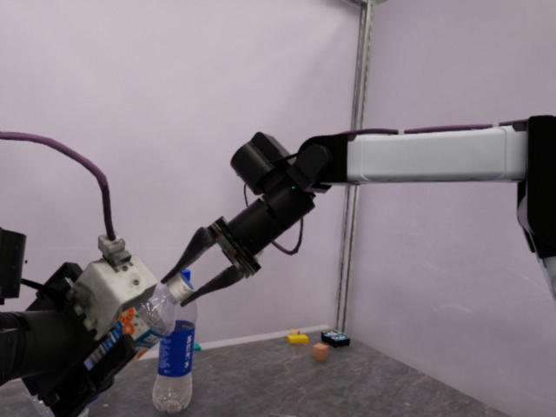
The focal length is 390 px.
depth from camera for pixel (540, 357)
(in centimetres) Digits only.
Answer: 74
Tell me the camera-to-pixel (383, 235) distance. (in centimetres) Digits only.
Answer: 107
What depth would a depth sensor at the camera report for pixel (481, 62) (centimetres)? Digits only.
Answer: 86
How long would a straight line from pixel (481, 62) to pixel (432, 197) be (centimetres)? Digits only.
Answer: 31
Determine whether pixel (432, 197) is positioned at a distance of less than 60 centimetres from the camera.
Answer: Nope
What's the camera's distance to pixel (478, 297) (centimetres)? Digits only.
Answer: 84
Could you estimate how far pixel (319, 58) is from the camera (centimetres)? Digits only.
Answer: 108
